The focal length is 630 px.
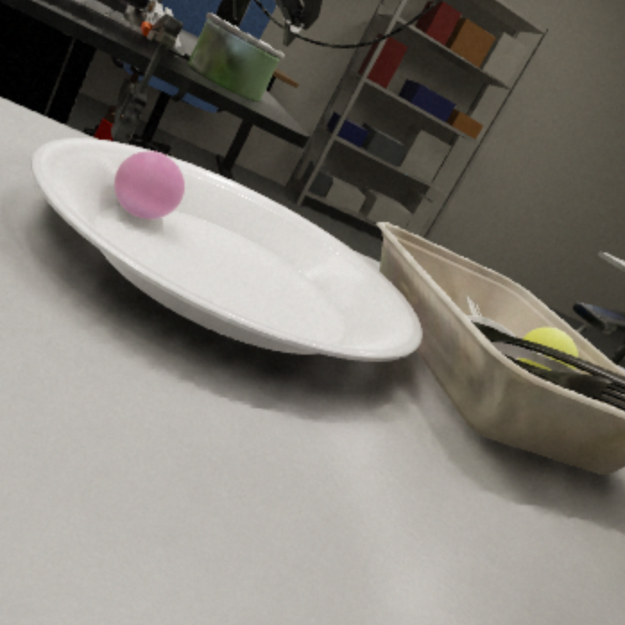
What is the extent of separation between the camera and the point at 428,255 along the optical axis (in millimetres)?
492

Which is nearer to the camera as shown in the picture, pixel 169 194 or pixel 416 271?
pixel 169 194

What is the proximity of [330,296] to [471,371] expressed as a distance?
4.52 inches

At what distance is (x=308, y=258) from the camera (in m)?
0.434

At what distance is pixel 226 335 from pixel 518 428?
6.30 inches

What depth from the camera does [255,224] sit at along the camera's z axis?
1.446 feet

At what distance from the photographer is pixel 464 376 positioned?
339 mm

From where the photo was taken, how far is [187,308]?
0.913 ft

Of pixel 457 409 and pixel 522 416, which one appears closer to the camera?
pixel 522 416

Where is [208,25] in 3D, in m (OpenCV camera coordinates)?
(-0.123, -0.340, 0.723)

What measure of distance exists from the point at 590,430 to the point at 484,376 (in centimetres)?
6.9

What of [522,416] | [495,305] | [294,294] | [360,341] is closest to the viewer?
[522,416]

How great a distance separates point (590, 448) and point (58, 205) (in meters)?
0.298

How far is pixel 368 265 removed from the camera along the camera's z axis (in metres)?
0.430

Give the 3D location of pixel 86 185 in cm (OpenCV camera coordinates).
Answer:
(-12.3, -6.9, 34.1)

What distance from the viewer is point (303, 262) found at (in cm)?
43.2

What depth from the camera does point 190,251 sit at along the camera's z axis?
0.363 m
